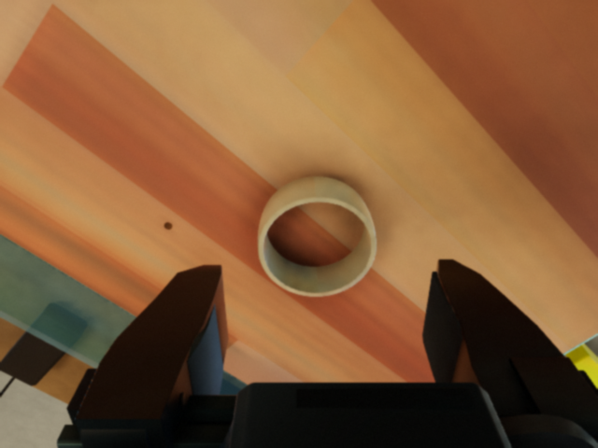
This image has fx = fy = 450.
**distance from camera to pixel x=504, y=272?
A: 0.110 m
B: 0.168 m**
B

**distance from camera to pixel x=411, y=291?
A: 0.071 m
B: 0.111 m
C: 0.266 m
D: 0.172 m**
D

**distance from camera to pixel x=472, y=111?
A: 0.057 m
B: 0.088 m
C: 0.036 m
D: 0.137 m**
D

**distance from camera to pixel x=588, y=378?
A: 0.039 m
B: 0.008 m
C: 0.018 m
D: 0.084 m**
D

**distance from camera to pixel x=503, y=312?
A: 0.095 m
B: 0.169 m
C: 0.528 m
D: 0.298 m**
A

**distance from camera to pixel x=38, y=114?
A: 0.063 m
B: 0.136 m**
B

